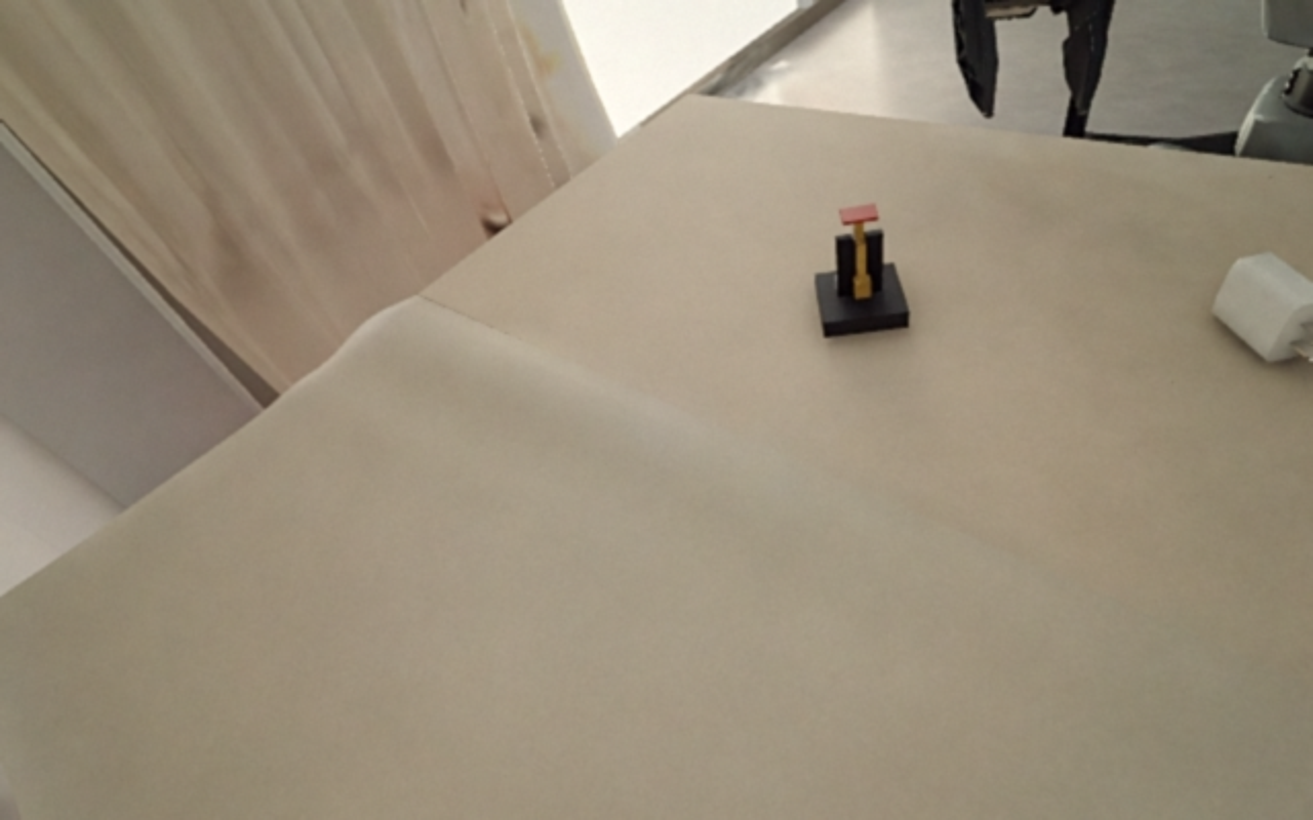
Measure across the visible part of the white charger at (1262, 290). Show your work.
True size ≈ 5.6 cm
Edge pixels: (1262, 254), (1262, 356)
Size in pixels = 356 − 254 = 102 px
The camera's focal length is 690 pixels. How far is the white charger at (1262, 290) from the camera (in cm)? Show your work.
Distance from the camera = focal length × true size / size in pixels = 690 × 5.6 / 102 = 37.9 cm
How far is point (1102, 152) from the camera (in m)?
0.547
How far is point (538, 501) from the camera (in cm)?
42.7
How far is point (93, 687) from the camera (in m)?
0.409
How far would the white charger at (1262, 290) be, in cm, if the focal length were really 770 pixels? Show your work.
Distance from the camera = focal length × true size / size in pixels = 770 × 5.6 / 102 = 42.3 cm
